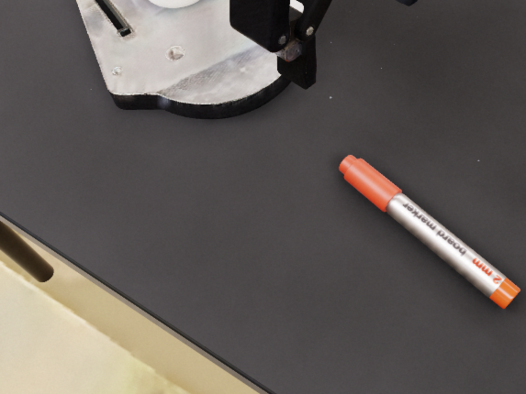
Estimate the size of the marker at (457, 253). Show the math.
True size ≈ 9.4 cm
Edge pixels: (391, 198), (512, 299)
Size in pixels = sqrt((512 - 391)^2 + (299 - 198)^2) = 158 px
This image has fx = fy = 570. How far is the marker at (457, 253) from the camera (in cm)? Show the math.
Depth = focal length * true size / size in pixels = 570 * 9.4 / 158 = 33.9 cm
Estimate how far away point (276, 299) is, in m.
0.362
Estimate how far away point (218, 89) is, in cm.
43.1
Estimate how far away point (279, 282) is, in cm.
36.8
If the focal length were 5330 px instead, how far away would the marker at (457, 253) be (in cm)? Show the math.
Depth = focal length * true size / size in pixels = 5330 * 9.4 / 158 = 317.1 cm
